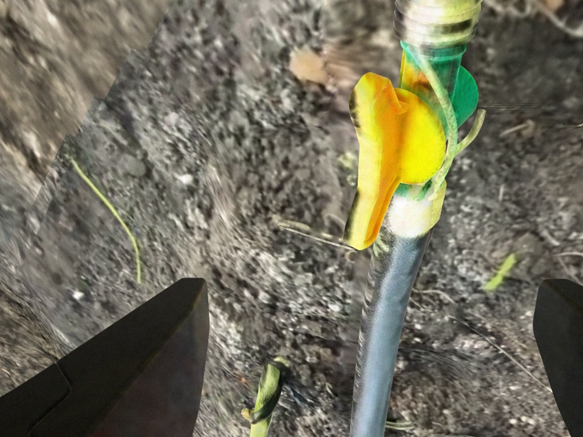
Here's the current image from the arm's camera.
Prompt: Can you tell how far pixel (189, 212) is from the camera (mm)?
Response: 389mm

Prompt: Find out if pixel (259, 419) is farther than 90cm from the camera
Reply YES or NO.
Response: NO

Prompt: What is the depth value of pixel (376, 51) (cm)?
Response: 21.6cm

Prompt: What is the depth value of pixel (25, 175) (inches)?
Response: 19.9in

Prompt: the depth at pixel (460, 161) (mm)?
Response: 242mm

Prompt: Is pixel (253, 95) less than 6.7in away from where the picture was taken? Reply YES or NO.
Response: NO

